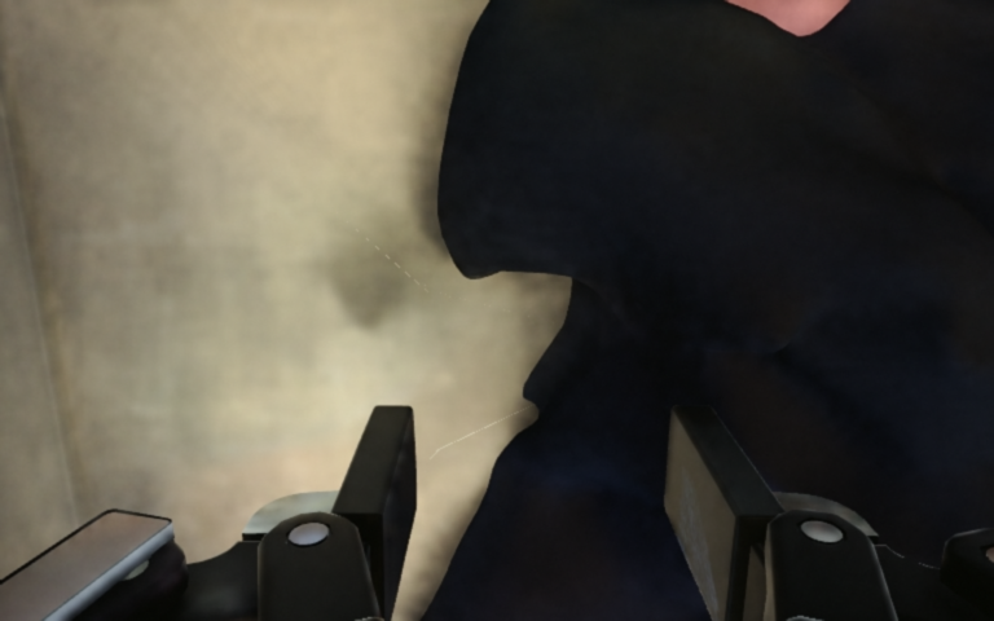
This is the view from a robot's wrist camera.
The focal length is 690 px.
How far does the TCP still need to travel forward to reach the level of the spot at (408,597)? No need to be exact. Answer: 0.08 m
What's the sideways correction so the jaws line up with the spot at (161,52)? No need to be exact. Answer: 0.10 m left
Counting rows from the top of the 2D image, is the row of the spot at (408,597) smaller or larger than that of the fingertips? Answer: larger
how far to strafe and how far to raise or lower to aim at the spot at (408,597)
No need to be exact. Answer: 0.04 m left; 0.09 m down
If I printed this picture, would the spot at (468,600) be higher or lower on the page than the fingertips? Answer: lower
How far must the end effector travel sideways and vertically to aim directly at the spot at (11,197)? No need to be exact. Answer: 0.13 m left; 0.04 m up
